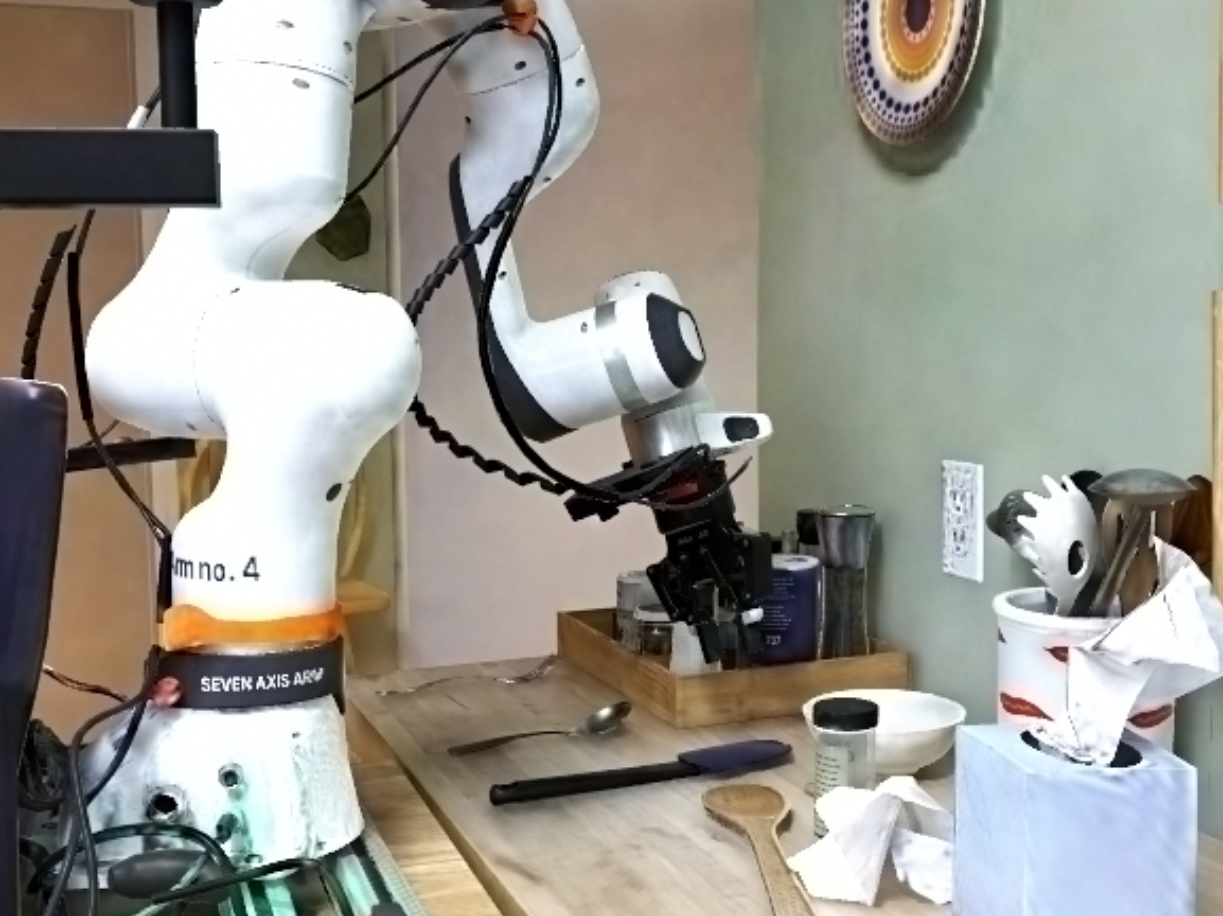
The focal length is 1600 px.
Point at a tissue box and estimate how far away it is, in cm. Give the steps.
Position in the image: (1099, 840)
Endpoints: (953, 856), (1197, 856)
Size in pixels = 1197 - 953 = 244 px
Real size ≈ 15.5 cm
Depth = focal length · real size / size in pixels = 1600 · 15.5 / 244 = 101.6 cm
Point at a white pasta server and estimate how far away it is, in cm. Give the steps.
Position in the image: (1075, 524)
Endpoints: (1032, 551), (1097, 536)
Size in pixels = √((1097 - 1032)² + (551 - 536)²) = 67 px
Real size ≈ 4.9 cm
Depth = focal length · real size / size in pixels = 1600 · 4.9 / 67 = 117.0 cm
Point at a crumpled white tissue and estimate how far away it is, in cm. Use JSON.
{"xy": [853, 830], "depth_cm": 106.5}
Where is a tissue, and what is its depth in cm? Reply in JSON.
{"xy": [1147, 647], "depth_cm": 95.5}
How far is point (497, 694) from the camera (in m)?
1.704
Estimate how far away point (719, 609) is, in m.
1.717
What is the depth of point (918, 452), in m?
1.626
